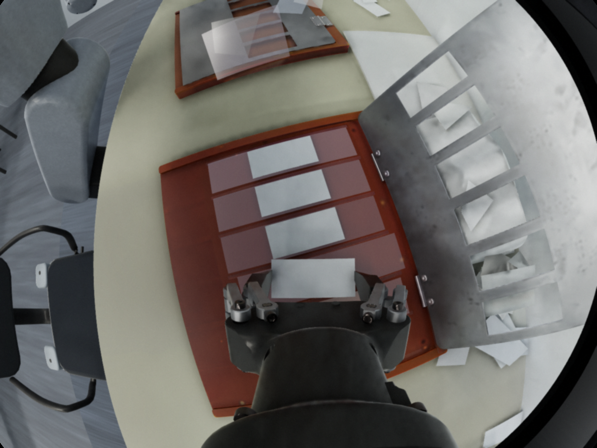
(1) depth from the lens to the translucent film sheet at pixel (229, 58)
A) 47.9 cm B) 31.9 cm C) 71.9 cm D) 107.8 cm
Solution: B)
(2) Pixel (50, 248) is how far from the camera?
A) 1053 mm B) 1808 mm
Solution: A)
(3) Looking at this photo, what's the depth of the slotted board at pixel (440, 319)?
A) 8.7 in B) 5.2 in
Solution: A)
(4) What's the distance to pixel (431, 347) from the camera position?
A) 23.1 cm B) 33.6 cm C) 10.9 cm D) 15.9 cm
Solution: A)
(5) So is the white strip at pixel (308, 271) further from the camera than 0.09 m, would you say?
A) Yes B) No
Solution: A)
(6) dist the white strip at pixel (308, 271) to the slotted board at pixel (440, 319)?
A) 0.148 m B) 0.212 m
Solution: A)
